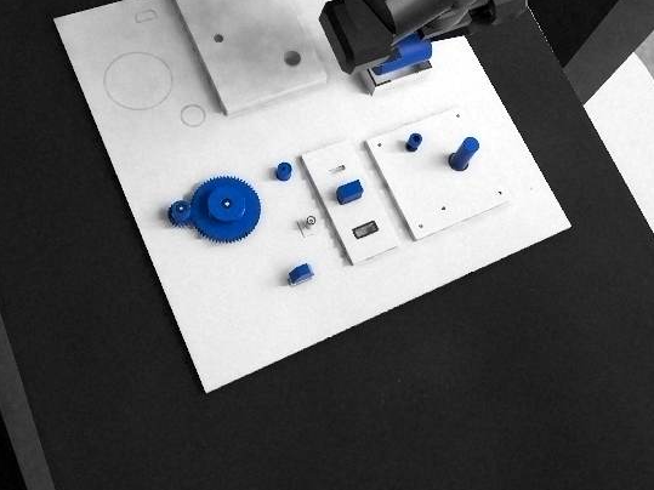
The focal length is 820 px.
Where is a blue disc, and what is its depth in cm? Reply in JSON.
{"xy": [219, 217], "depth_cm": 72.1}
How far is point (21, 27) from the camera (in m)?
0.777
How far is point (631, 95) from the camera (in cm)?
163.0
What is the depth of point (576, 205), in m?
0.840
